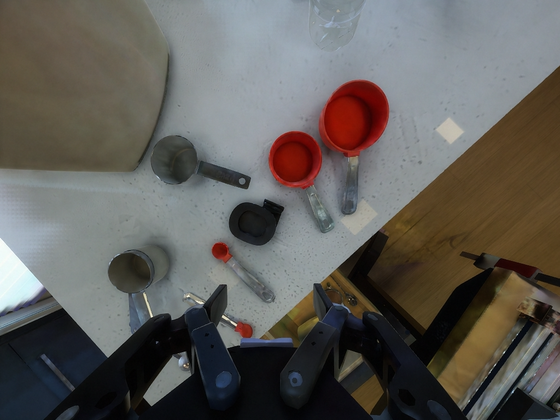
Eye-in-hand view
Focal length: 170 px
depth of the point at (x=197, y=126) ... 24.7 cm
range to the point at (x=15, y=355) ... 84.7 cm
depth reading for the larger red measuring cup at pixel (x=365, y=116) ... 22.0 cm
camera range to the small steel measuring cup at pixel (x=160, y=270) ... 23.5 cm
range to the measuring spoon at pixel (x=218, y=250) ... 24.6 cm
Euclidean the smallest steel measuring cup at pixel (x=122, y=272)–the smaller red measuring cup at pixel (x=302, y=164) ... 28.6 cm
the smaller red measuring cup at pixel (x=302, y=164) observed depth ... 23.4 cm
